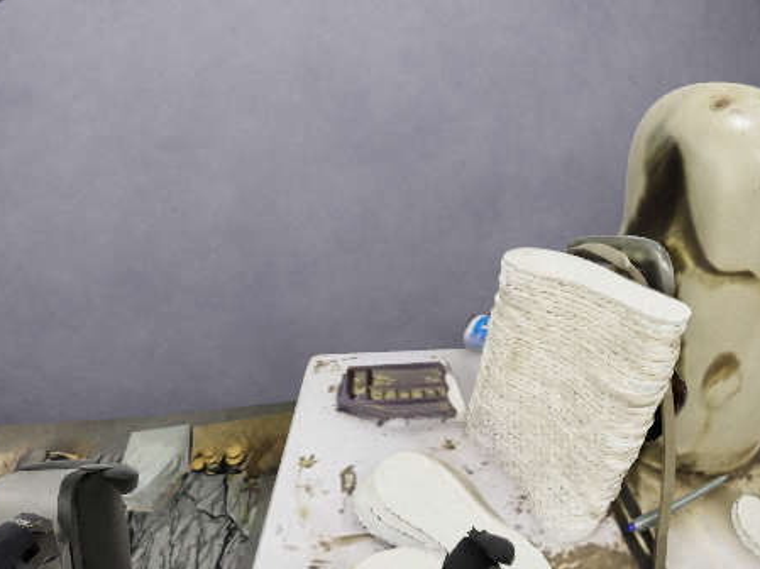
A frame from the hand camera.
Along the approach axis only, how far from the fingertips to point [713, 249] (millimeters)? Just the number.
97
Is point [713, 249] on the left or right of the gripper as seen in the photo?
right
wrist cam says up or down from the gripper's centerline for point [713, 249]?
up
